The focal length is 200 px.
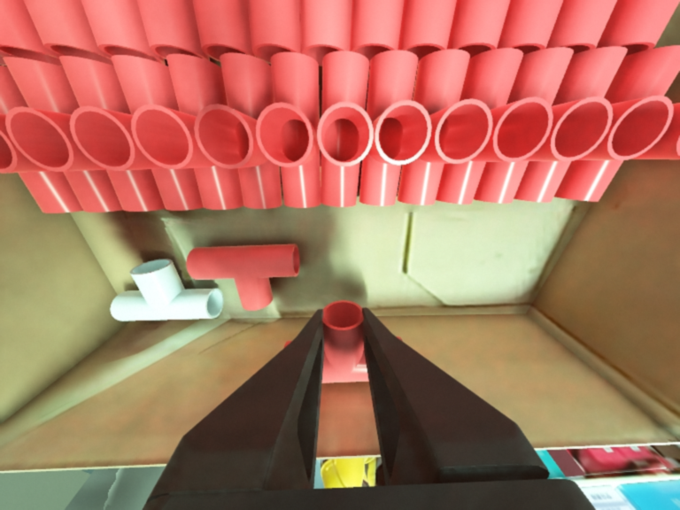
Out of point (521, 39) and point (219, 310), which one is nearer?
point (521, 39)

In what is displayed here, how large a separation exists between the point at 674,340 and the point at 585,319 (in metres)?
0.037

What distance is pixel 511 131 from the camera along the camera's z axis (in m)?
0.097

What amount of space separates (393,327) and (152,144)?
0.193 metres

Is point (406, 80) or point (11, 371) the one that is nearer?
point (406, 80)

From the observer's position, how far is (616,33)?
91 mm

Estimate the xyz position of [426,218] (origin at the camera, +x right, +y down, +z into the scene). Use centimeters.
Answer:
(6.4, -2.7, 14.6)

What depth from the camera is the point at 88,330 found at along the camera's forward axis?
0.151 meters

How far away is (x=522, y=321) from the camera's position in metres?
0.179

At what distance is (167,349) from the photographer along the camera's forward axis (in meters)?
0.156

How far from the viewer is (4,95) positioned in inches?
3.74

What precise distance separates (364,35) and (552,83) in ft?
0.300

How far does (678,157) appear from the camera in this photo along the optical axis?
0.285ft

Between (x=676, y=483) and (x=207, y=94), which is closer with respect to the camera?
(x=207, y=94)

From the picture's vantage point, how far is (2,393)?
0.112 m

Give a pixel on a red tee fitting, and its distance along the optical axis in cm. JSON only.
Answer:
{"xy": [240, 259], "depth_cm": 13.4}

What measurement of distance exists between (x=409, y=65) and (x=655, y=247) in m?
0.173

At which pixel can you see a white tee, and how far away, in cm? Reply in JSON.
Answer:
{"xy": [162, 303], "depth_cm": 14.8}

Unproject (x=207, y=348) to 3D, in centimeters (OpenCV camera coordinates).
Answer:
(-10.5, 7.4, 15.6)
